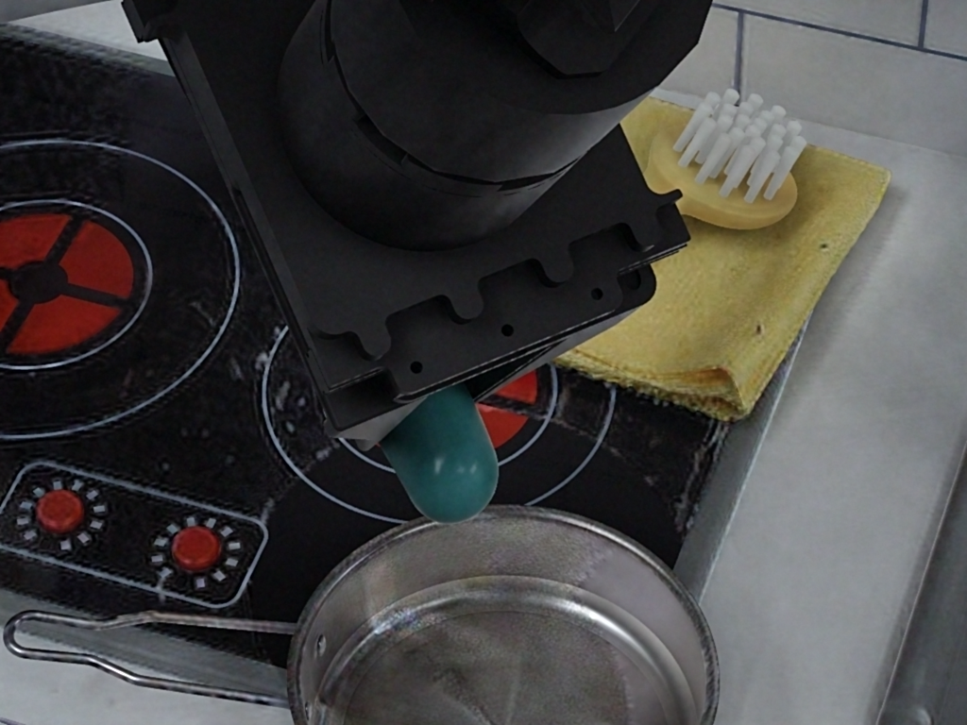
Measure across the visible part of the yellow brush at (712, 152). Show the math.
Physical size ~ 3.7 cm
Edge pixels: (655, 137), (791, 174)
Size in the image = sqrt((791 - 655)**2 + (174 - 137)**2) = 141 px
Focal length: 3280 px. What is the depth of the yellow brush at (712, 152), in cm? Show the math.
Distance = focal length * physical size / size in the image = 3280 * 3.7 / 141 = 86.1 cm
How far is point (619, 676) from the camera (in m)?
0.782
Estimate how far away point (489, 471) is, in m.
0.708
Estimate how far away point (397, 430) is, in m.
0.713
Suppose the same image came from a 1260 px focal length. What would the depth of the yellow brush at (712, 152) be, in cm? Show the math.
Distance = focal length * physical size / size in the image = 1260 * 3.7 / 141 = 33.1 cm
